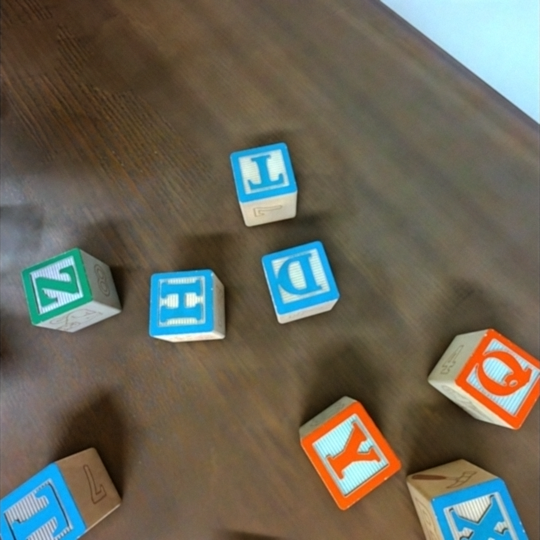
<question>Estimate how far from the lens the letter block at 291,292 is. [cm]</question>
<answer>About 15.8cm.</answer>
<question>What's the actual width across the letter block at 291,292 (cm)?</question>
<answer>About 3.0cm.</answer>
